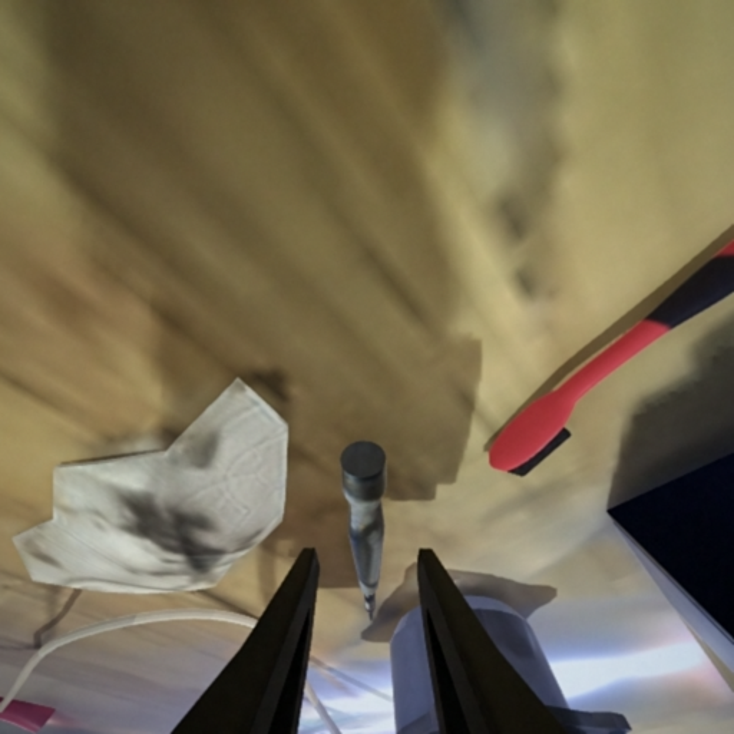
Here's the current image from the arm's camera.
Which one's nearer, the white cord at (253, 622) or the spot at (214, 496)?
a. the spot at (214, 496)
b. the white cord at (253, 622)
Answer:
a.
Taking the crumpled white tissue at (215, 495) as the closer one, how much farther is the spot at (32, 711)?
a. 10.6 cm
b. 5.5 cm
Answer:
a.
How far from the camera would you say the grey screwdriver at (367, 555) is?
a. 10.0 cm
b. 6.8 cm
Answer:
a.
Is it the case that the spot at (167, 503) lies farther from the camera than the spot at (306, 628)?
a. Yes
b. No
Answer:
a.
